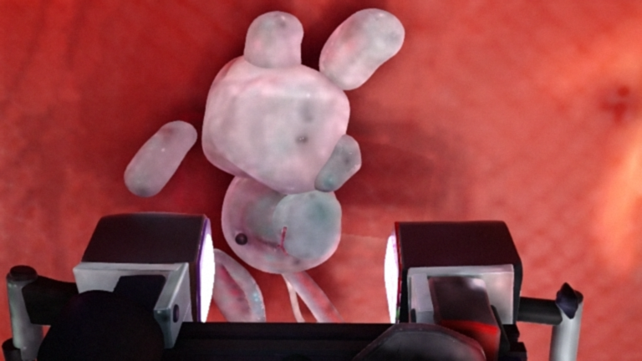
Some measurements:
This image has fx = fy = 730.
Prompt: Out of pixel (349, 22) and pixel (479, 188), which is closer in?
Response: pixel (349, 22)

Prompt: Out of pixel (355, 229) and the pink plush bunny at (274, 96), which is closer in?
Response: pink plush bunny at (274, 96)

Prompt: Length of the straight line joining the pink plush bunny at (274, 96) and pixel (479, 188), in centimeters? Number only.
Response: 8.0

